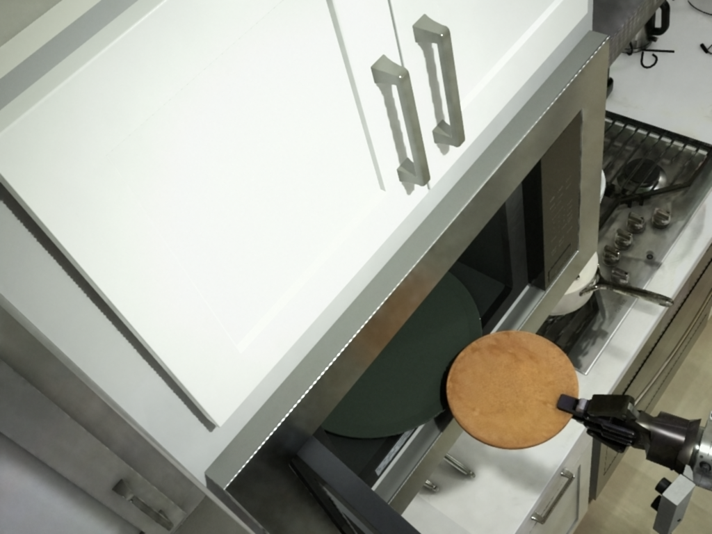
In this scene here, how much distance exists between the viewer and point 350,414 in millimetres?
1145

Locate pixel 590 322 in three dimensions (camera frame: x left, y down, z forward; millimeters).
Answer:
(-567, 135, 1821)

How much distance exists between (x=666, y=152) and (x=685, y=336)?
0.520 metres

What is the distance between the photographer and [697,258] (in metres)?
1.910

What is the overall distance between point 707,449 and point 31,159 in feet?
2.748

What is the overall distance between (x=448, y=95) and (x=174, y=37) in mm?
314

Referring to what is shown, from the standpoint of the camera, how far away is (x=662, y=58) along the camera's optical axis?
7.712ft

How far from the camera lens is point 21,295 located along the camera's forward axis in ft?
1.650

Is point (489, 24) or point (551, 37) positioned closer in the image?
point (489, 24)

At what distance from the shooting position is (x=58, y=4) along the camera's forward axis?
0.429m

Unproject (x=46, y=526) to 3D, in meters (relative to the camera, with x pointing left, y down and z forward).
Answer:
(0.411, 0.344, 1.001)

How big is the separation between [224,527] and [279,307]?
1.223m

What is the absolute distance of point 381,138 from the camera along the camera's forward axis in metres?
0.715

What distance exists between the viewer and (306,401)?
0.793 m

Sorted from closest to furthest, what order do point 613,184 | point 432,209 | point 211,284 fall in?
point 211,284 → point 432,209 → point 613,184

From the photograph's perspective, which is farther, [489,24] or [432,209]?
[432,209]

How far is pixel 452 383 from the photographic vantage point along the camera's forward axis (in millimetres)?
1097
